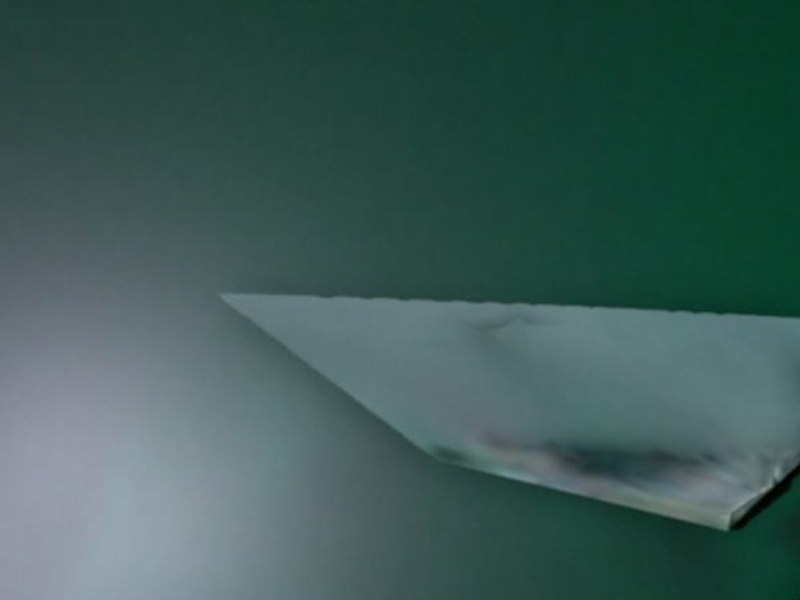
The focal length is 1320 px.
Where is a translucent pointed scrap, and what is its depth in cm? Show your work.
Position in the image: (581, 397)
Endpoints: (513, 478), (523, 303)
Span in the image = √((523 − 513)² + (478 − 303)²) = 175 px
Real span ≈ 3.0 cm
Distance = focal length × real span / span in the image = 1320 × 3.0 / 175 = 22.6 cm
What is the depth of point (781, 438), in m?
0.218
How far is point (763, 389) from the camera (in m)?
0.220
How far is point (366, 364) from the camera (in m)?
0.228
